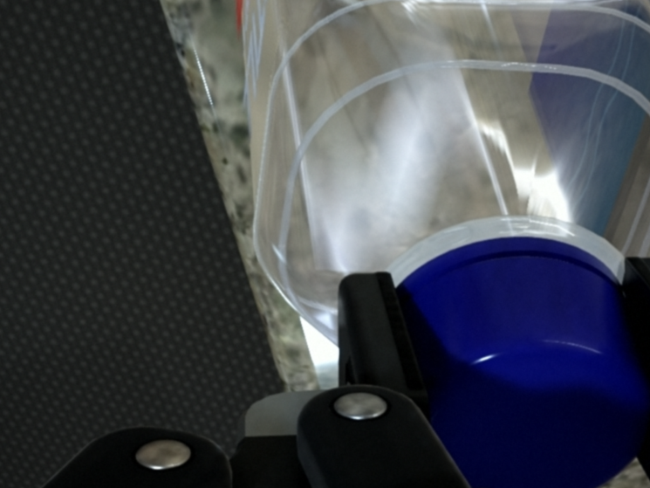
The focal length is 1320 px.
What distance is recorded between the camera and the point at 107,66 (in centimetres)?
141.7

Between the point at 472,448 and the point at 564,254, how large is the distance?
2.5 cm

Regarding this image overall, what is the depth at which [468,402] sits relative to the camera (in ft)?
0.499

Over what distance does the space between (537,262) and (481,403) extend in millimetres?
18

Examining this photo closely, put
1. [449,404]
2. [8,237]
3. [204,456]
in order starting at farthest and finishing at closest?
[8,237] > [449,404] > [204,456]

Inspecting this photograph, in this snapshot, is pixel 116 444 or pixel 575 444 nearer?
pixel 116 444

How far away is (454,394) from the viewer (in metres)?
0.151

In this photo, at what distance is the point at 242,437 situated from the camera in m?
0.131

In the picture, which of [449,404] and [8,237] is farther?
[8,237]

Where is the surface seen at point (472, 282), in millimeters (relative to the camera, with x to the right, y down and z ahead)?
(17, 4, 156)

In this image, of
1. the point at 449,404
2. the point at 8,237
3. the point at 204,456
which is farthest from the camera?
the point at 8,237

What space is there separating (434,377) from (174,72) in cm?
130.4

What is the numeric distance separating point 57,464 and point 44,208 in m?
0.457

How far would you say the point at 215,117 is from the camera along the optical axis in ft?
1.121

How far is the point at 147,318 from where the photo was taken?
1657 mm

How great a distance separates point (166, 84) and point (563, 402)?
4.304 feet

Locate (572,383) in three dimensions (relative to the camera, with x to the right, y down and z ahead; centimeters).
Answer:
(2.8, 1.6, 15.1)

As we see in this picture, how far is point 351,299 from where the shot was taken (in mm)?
156

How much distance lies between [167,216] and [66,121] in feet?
0.569

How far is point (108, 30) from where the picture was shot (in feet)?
4.555

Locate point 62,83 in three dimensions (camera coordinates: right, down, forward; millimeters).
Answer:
(-285, -175, 1427)

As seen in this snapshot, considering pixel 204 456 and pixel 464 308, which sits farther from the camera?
pixel 464 308

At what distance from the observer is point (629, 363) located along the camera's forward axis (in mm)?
152
